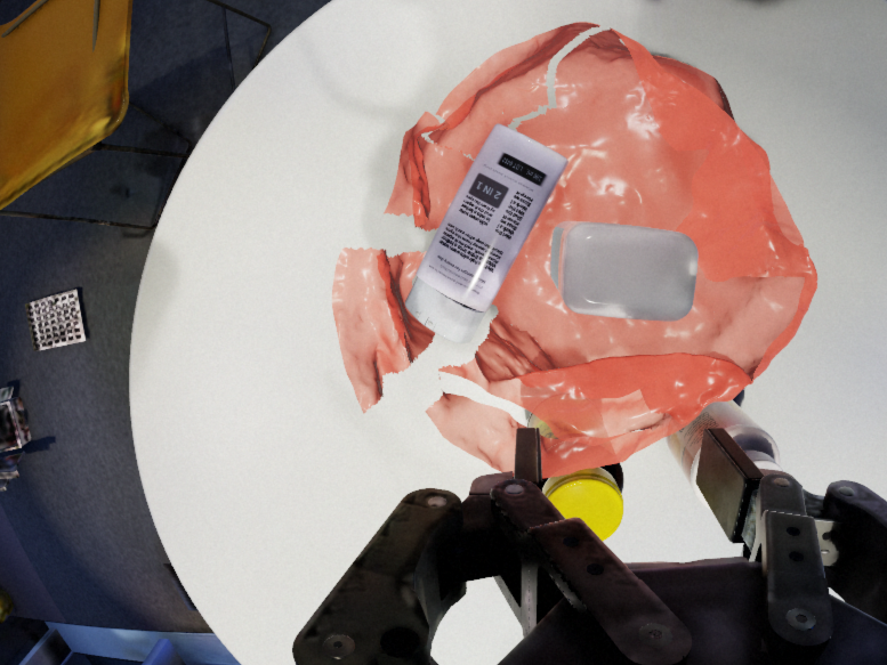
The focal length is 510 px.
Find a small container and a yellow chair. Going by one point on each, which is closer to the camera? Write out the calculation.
Small container: at (613, 254), depth ~ 20.2 cm
Yellow chair: at (48, 58), depth ~ 48.3 cm
Compare the depths: 20.2 < 48.3
Closer: small container
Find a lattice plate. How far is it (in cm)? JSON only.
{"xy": [62, 315], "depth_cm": 128.5}
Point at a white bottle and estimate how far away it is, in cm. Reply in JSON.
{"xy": [525, 165], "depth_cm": 24.3}
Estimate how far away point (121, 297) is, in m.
1.307
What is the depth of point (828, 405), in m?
0.332
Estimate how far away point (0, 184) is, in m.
0.518
